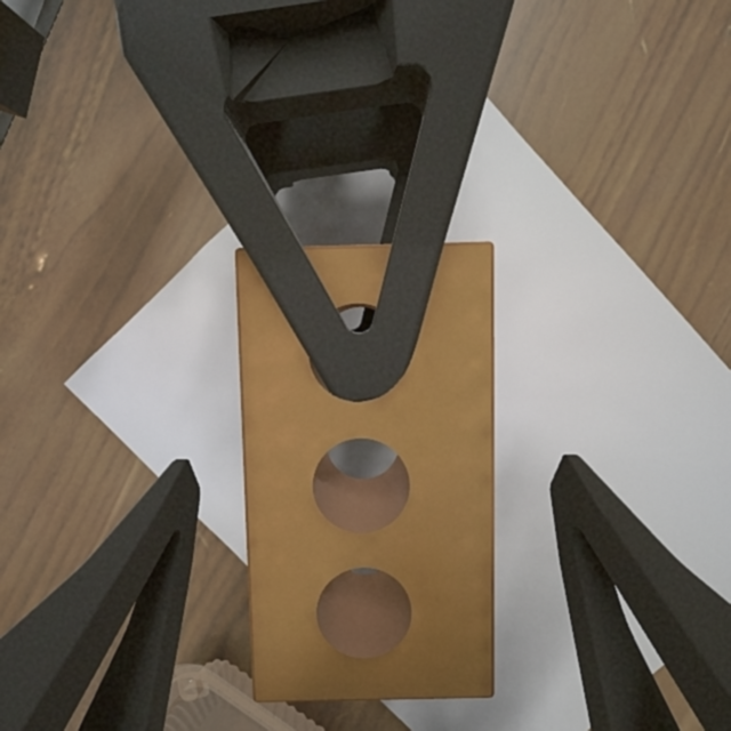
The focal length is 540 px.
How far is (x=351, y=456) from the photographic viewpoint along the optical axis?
0.24 m

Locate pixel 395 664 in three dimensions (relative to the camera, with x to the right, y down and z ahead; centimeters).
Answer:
(0.7, 6.5, 11.8)

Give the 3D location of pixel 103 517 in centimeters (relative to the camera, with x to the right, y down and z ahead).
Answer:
(-11.9, 6.9, 24.5)

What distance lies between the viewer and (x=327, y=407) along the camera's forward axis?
0.11 meters

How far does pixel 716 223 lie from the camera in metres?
0.23

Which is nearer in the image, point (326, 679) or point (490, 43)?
point (490, 43)

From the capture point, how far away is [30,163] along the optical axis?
231 mm

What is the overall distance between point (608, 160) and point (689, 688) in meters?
0.21

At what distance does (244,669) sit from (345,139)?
0.769 ft

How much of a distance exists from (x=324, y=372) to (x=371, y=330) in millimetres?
13

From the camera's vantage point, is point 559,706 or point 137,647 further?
point 559,706

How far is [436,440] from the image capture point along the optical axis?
0.371 feet

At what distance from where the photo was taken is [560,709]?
250 millimetres

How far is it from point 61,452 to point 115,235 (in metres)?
0.10

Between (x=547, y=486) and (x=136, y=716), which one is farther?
(x=547, y=486)

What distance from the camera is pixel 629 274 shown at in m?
0.23

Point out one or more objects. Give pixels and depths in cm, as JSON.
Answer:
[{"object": "brown block", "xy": [386, 624], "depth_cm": 12.8}]

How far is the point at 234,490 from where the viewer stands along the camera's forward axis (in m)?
0.24
